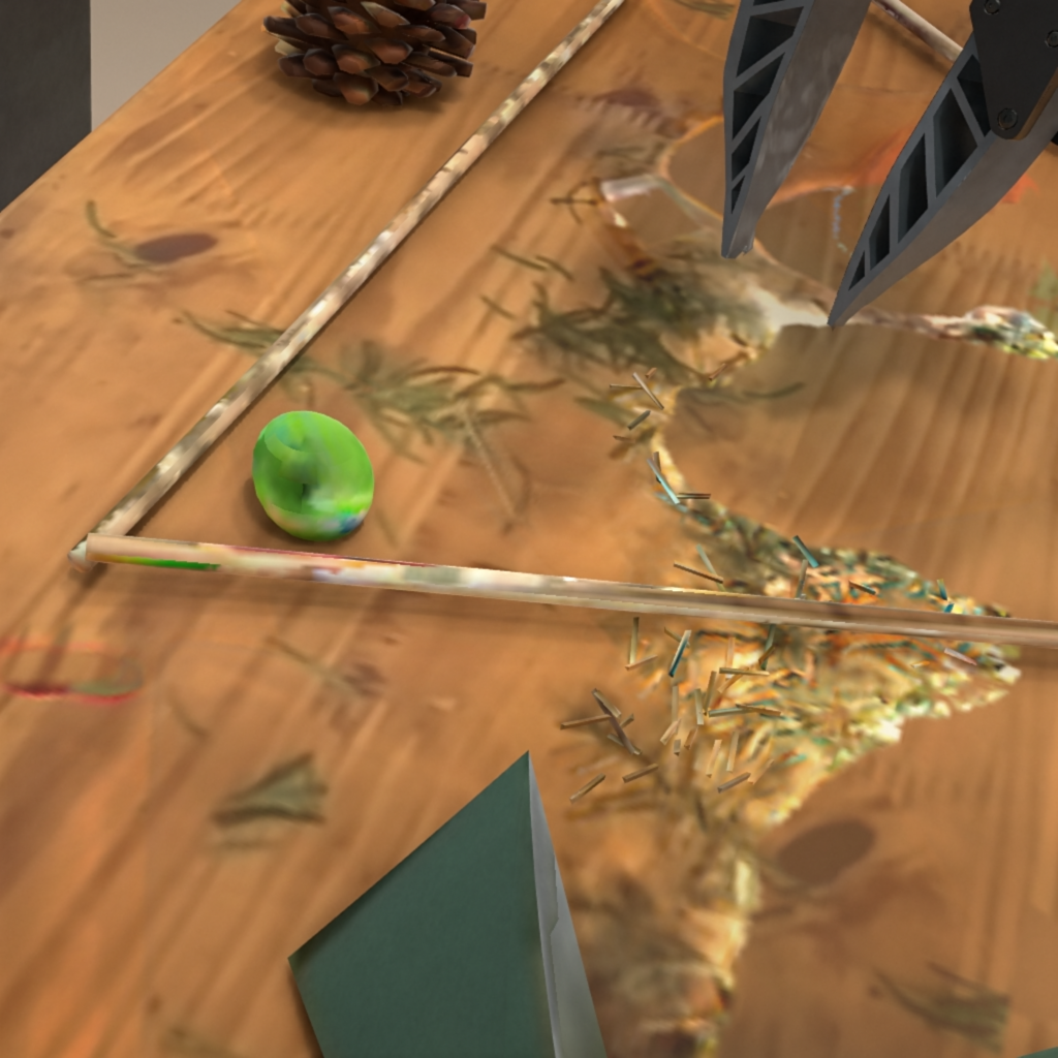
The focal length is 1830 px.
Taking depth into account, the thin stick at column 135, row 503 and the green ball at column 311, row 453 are thirty-eight millimetres apart.
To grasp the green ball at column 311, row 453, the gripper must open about twenty-six millimetres.
